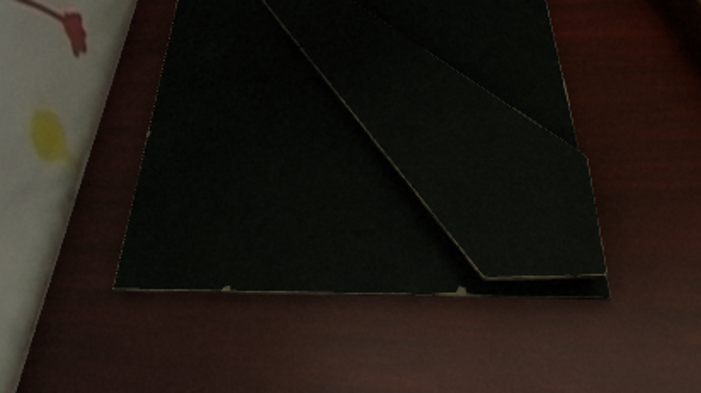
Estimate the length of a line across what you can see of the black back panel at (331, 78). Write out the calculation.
Physical span ≈ 20.3 cm
Endpoints: (159, 76), (564, 83)
Apparent span = sqrt((564 - 159)^2 + (83 - 76)^2) = 405 px
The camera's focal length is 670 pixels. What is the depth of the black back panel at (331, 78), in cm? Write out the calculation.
Depth = focal length * physical span / apparent span = 670 * 20.3 / 405 = 33.6 cm
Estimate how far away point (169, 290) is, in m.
0.287
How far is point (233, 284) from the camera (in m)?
0.283
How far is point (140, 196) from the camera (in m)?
0.317
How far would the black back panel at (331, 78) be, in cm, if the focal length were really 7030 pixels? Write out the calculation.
Depth = focal length * physical span / apparent span = 7030 * 20.3 / 405 = 352.4 cm
